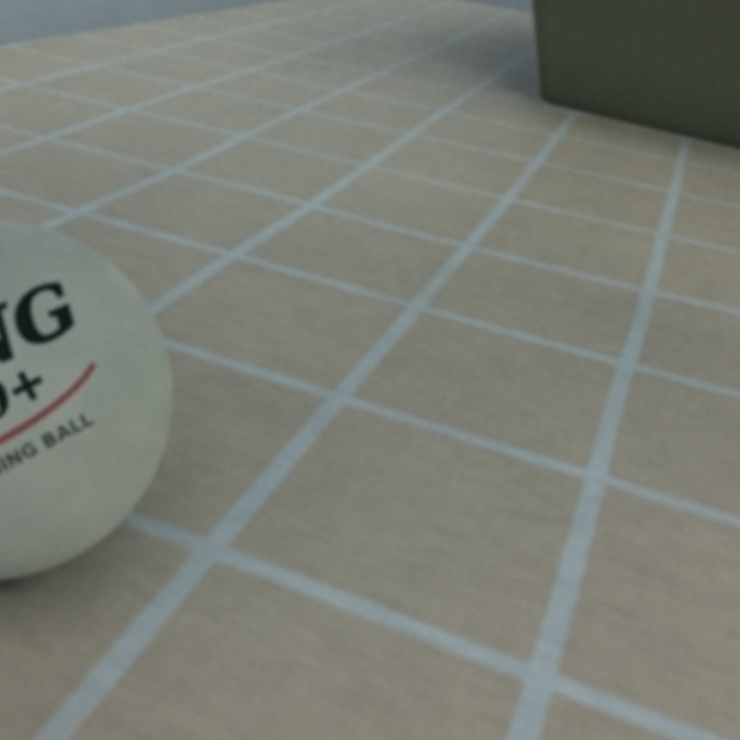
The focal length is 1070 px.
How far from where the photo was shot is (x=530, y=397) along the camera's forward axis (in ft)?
0.625

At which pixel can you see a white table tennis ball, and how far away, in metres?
(1,331), 0.101 metres

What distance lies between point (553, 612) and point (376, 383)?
58 mm

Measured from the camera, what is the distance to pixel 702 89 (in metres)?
0.403

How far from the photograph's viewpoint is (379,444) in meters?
0.166

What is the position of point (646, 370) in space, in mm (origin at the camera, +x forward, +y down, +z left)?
(210, -1, -51)

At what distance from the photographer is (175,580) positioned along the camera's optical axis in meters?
0.128

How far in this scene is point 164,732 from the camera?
108 mm

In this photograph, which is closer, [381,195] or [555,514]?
[555,514]

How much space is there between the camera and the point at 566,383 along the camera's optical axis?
0.198m

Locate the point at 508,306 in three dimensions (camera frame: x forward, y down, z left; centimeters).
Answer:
(22.8, -1.4, -2.8)

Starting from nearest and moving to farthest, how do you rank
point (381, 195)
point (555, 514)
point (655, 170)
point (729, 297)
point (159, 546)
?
point (159, 546)
point (555, 514)
point (729, 297)
point (381, 195)
point (655, 170)

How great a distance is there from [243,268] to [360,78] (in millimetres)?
237

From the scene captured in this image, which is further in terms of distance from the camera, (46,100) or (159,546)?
(46,100)

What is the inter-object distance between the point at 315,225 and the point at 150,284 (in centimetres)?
6.0

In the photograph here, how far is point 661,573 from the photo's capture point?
0.490ft

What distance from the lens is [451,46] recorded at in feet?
1.812

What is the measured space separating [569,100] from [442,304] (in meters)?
0.237
